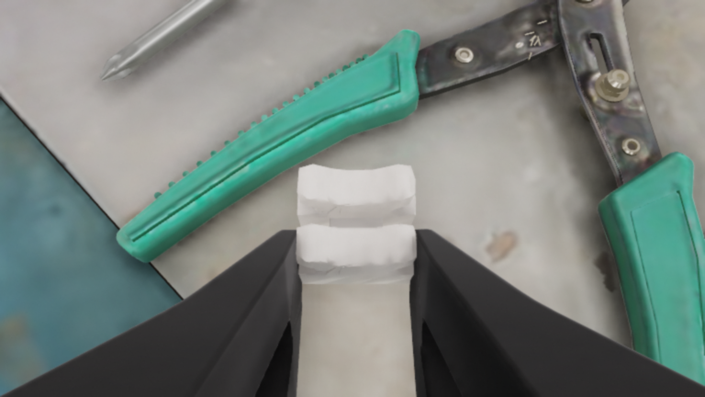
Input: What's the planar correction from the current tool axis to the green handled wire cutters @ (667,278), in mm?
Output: right 64 mm, down 16 mm
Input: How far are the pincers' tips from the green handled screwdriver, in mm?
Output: 84 mm
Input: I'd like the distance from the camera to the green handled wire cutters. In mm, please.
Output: 109 mm
